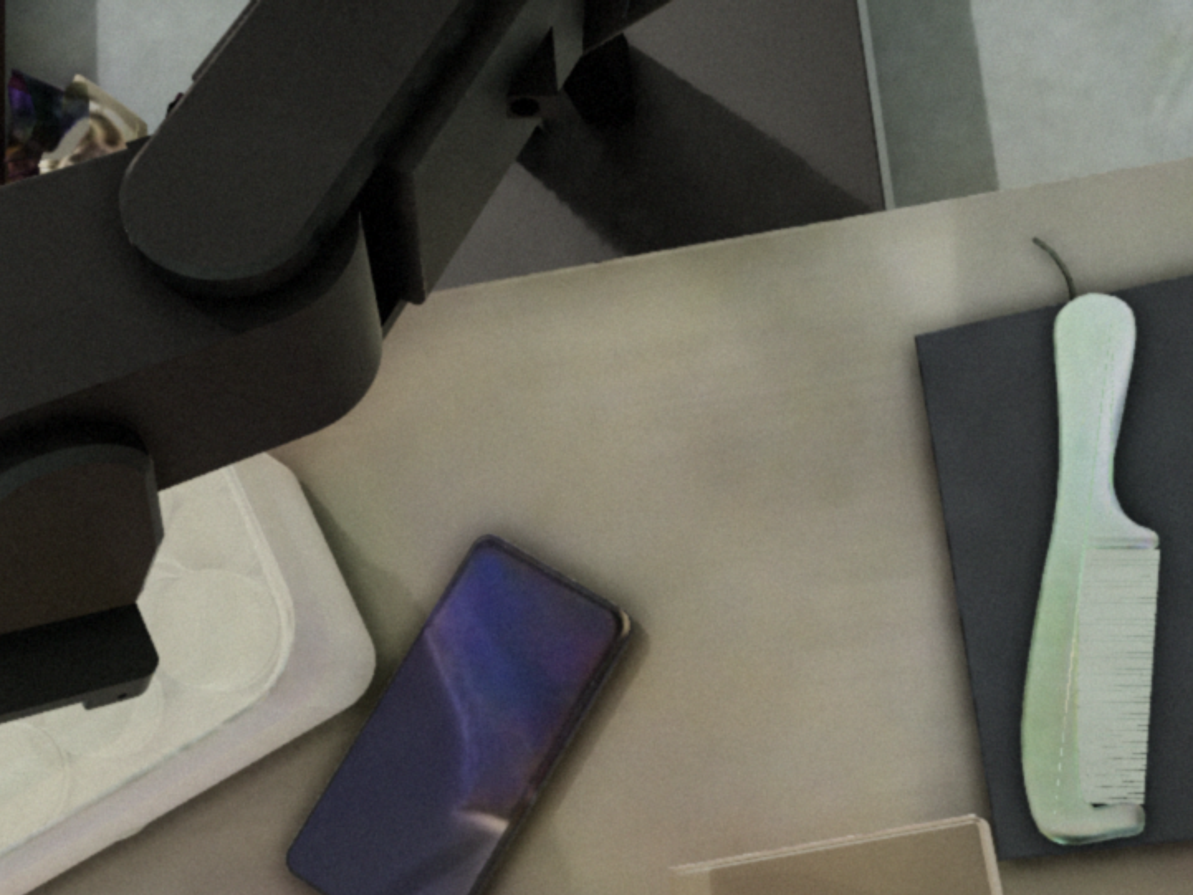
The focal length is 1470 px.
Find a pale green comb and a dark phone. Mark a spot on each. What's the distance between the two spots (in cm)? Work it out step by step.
Pale green comb: at (1106, 672), depth ~ 53.2 cm
Dark phone: at (424, 871), depth ~ 56.0 cm
Offset in the image plane ~ 26.5 cm
Depth offset = 56.0 - 53.2 = 2.8 cm
Total distance = sqrt(offset in the image plane**2 + depth offset**2) = sqrt(26.5**2 + 2.8**2) = 26.6 cm
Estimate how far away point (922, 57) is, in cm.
167.0
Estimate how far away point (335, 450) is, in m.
0.611
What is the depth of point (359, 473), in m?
0.607
